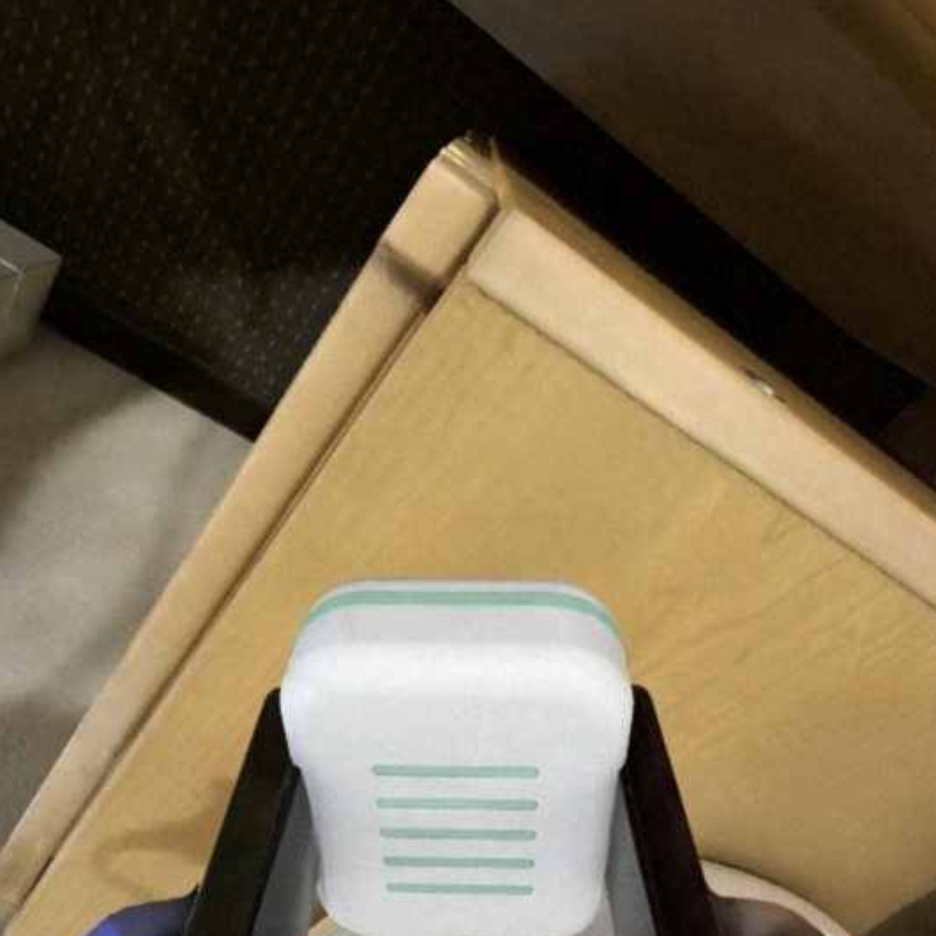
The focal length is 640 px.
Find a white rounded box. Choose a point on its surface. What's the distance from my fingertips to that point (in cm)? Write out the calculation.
Where the fingertips would meet: at (462, 718), depth ≈ 9.6 cm
White rounded box: at (497, 763), depth ≈ 7.5 cm
Forward = object depth − fingertip depth = 7.5 − 9.6 = -2.1 cm
Right of the fingertips ≈ 0.5 cm
Down from the fingertips ≈ -0.4 cm
Straight-line distance = √(forward² + right² + down²) = √((-2.1)² + 0.5² + (-0.4)²) = 2.2 cm
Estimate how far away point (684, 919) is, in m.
0.062
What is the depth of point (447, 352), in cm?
15.0
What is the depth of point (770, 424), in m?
0.154
